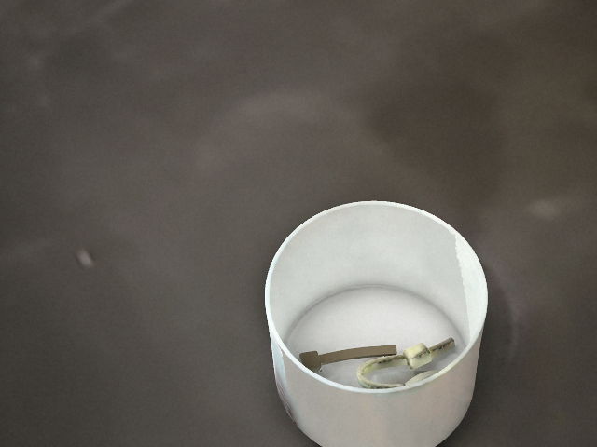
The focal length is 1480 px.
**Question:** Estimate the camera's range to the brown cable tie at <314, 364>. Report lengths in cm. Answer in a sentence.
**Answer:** The z-distance from the camera to the brown cable tie at <314, 364> is 37.2 cm.

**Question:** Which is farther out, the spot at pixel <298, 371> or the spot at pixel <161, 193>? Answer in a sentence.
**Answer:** Of the two, the spot at pixel <298, 371> and the spot at pixel <161, 193>, the farther is the spot at pixel <161, 193>.

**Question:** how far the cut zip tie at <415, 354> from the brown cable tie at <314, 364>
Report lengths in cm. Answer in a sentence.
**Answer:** The distance of the cut zip tie at <415, 354> from the brown cable tie at <314, 364> is about 2.5 cm.

